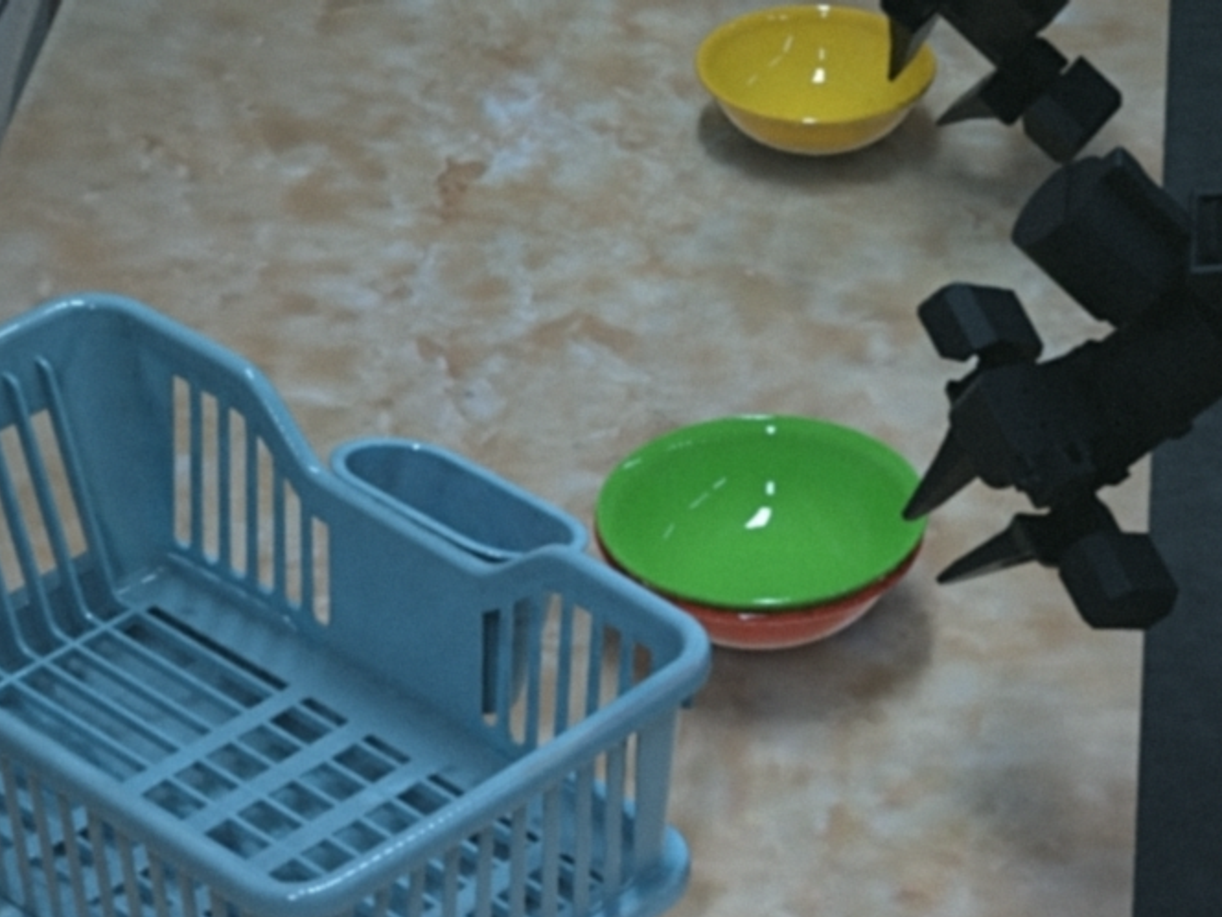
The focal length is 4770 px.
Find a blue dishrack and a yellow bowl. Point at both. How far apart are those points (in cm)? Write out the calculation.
Blue dishrack: at (164, 849), depth ~ 204.7 cm
Yellow bowl: at (816, 109), depth ~ 293.4 cm
Offset across the image ~ 51.2 cm
Depth offset = 293.4 - 204.7 = 88.7 cm
Distance = sqrt(offset across the image**2 + depth offset**2) = sqrt(51.2**2 + 88.7**2) = 102.4 cm
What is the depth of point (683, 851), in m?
2.243
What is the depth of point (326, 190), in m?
2.859
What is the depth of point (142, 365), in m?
2.388
